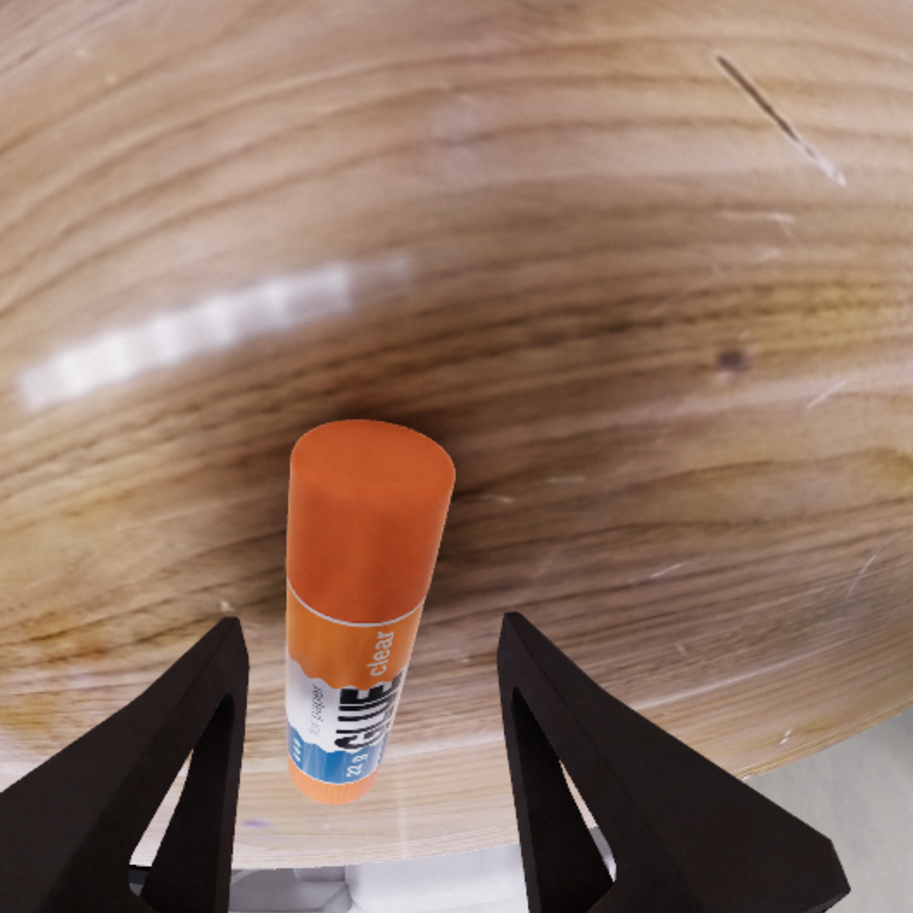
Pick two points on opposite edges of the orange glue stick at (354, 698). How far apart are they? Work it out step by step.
Actual size ≈ 2.4 cm
Edge pixels: (286, 687), (396, 705)
Size in the image = √((396 - 286)² + (705 - 687)²) = 111 px
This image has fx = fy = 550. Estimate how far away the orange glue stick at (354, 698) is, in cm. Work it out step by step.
Distance = focal length × actual size / size in the image = 550 × 2.4 / 111 = 11.9 cm
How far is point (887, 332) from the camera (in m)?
0.087
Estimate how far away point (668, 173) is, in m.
0.072
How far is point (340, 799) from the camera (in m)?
0.137
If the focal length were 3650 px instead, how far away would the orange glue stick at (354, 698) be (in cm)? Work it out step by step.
Distance = focal length × actual size / size in the image = 3650 × 2.4 / 111 = 78.9 cm
